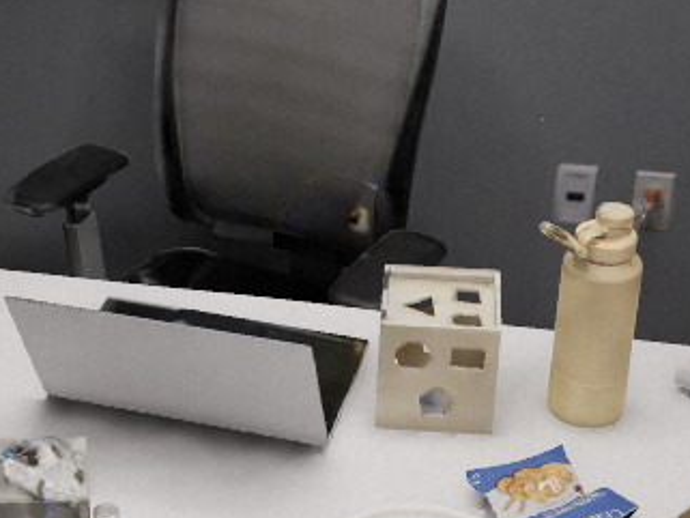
the depth at the point at <448, 471>?
Answer:
2.17 m.
camera to the wooden shape sorter cube at <463, 377> distance pls
Answer:
2.20 m.
Find the distance between the laptop at <209, 390> and the camera.
Answer:
2.15 m.
Tell me the distance from the viewpoint to the point at <495, 170>.
Answer:
3.48 m.
What distance separates the point at <168, 117> from the camera?
Answer:
3.13 m.
